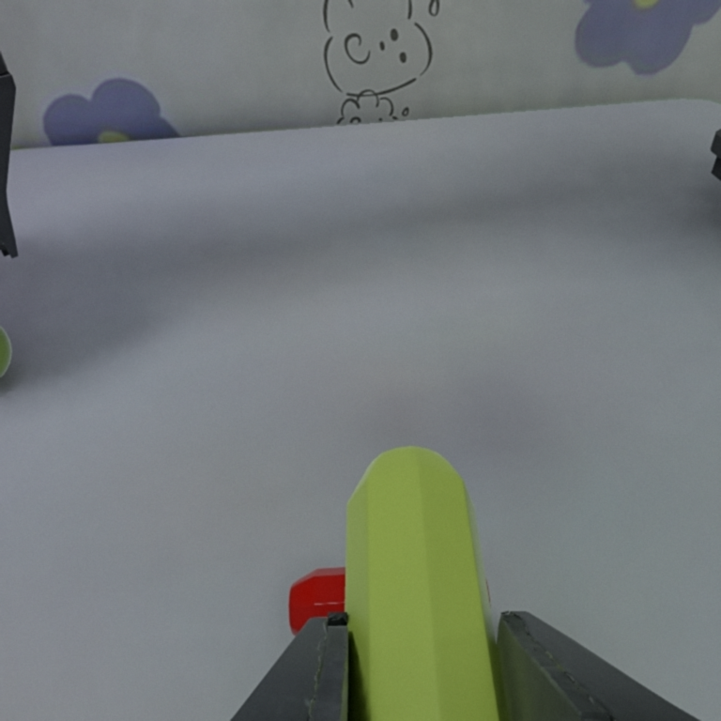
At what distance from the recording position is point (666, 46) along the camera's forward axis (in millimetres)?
511

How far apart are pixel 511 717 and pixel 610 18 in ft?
1.825

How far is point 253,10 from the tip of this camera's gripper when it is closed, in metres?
0.491

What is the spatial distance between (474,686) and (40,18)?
532mm

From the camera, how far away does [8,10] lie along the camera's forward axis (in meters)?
0.438

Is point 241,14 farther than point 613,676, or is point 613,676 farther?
point 241,14

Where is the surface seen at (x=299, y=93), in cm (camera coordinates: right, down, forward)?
(-5.0, -21.7, 50.0)

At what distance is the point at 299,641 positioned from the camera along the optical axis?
0.238ft

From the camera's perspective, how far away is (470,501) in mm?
94

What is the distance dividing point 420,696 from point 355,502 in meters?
0.031

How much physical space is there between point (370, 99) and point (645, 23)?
0.751 ft

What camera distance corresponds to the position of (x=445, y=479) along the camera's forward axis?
3.56 inches

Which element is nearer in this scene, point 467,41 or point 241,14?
point 241,14

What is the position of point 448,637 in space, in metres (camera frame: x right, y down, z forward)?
(0.010, 0.033, 0.072)

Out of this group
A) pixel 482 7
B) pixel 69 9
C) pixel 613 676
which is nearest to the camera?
pixel 613 676

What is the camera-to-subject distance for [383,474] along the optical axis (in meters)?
0.091

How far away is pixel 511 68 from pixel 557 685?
1.772ft

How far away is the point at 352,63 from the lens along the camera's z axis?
1.623 ft

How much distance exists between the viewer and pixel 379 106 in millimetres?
520

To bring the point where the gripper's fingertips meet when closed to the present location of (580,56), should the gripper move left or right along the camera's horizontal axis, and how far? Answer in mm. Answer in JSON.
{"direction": "right", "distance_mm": 174}

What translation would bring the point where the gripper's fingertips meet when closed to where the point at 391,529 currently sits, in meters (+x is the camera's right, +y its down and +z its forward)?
(-0.004, -0.017, 0.000)

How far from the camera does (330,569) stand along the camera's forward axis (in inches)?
6.63

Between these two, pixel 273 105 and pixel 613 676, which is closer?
pixel 613 676

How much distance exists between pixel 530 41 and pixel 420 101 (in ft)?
0.323

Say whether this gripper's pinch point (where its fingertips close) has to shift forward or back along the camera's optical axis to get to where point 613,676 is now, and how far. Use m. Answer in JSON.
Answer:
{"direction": "back", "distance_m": 0.024}

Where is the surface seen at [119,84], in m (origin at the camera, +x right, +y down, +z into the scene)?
(-0.189, -0.217, 0.483)

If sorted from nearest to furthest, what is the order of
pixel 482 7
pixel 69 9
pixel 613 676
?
pixel 613 676 < pixel 69 9 < pixel 482 7
